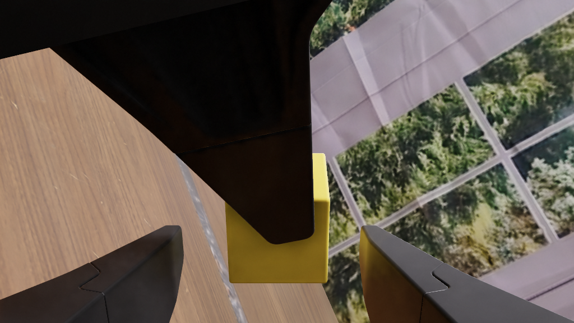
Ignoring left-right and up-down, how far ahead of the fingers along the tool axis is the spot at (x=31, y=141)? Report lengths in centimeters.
~28.2 cm
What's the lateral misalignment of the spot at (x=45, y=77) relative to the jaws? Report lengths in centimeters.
left 19.4 cm
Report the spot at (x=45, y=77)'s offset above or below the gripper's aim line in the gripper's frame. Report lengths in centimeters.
down 8.9 cm
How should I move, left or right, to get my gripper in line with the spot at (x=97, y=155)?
left
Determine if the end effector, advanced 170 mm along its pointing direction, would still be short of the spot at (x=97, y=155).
yes
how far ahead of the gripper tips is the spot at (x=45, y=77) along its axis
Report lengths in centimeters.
~36.2 cm
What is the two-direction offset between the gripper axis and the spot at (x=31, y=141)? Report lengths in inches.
left 7.1 in, then down 4.3 in
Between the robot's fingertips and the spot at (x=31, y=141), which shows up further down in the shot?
the robot's fingertips
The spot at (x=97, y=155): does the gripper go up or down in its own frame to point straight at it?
down
